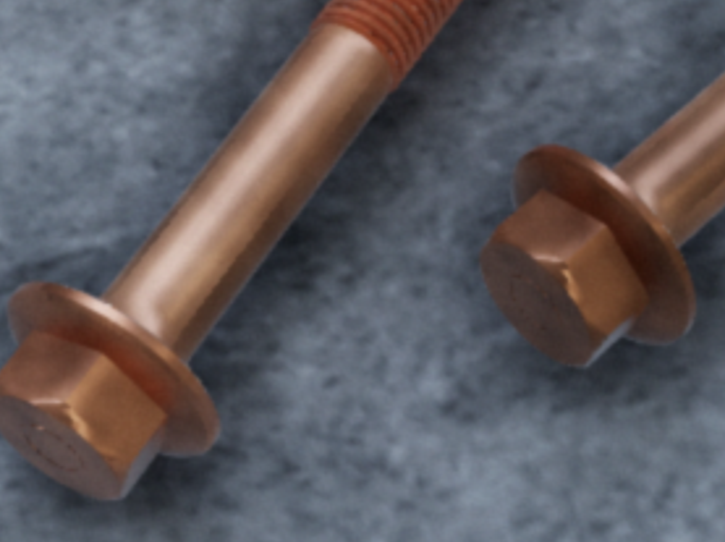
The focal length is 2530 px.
What's the z-distance of pixel <433, 82> from the camera? 23.5 cm.
Quick check: how far is pixel <697, 3> from pixel <79, 11>? They're about 5.8 cm apart.
How far into the scene is pixel <79, 11>, counting from the camera? Roughly 23.7 cm.
i need the depth for pixel <605, 257> Estimated at 20.8 cm.
What's the z-distance of pixel <697, 3> from the camera? Its depth is about 23.8 cm.
Tell me the distance from the viewpoint to pixel <535, 129>. 23.3 cm, roughly.
